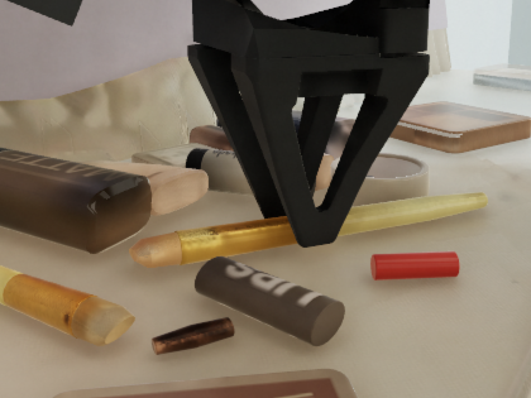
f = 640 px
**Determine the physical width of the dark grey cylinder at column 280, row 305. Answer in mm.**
14 millimetres

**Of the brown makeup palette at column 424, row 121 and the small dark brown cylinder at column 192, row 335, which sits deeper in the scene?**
the brown makeup palette

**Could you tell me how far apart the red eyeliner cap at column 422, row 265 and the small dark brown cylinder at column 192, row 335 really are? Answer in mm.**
87 millimetres

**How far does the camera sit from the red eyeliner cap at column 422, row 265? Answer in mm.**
224 millimetres

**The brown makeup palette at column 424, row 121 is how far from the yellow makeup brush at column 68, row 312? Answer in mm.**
289 millimetres

